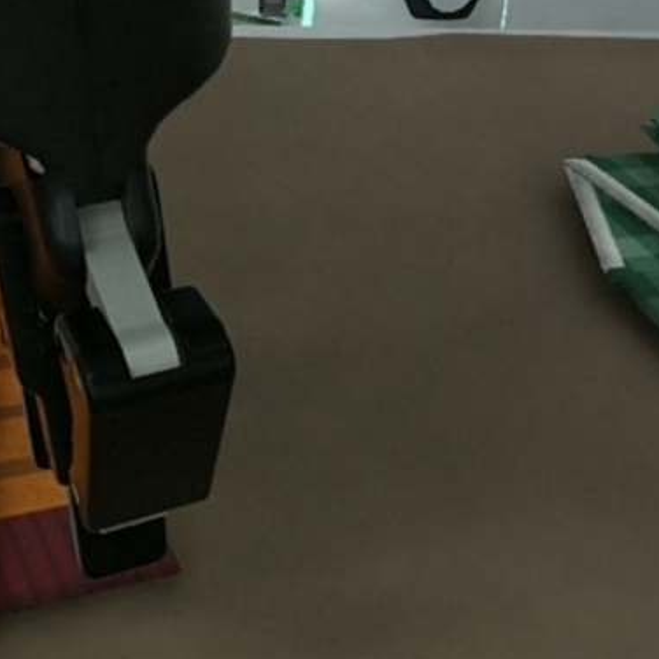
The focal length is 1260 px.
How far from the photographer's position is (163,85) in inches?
8.75

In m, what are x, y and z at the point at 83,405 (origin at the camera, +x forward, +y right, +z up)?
(0.218, -0.043, -0.013)

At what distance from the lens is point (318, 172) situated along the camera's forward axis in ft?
1.815

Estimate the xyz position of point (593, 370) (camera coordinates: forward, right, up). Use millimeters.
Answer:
(455, 95, -15)

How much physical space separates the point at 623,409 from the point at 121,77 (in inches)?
10.62

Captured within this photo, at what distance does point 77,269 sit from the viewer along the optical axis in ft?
0.747

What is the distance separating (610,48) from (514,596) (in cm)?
45.6

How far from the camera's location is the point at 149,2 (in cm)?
21.2

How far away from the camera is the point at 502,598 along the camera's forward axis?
352mm

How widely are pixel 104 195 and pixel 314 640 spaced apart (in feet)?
0.495

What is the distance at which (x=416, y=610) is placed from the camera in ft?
1.125

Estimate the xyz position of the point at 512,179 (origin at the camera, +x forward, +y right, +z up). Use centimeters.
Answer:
(57.5, 8.2, 6.7)

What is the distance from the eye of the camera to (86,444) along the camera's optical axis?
22.6 centimetres

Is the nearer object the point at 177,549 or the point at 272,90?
the point at 177,549

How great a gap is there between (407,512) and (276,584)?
0.053 meters

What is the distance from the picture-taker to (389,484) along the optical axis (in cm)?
38.6

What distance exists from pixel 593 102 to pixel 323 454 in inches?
13.42

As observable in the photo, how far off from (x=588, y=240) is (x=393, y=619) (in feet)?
0.808

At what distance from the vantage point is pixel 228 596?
337 mm
